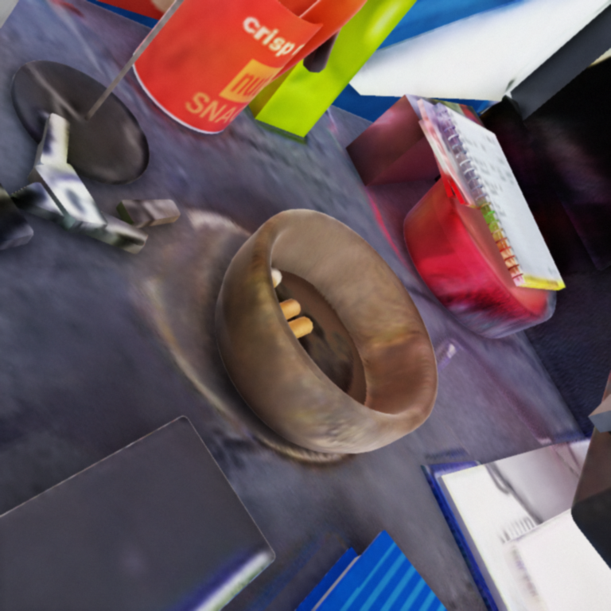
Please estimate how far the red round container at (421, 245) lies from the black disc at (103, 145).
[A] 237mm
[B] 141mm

A

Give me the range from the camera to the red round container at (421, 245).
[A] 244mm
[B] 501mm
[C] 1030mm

B

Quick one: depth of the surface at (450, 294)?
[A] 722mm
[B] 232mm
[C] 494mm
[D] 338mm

C

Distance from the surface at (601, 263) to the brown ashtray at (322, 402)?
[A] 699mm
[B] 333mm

B

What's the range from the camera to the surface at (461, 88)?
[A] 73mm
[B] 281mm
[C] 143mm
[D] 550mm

D

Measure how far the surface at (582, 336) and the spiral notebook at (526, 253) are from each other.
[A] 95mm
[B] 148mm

A

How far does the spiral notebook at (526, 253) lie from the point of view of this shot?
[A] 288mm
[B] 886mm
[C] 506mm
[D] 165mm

C

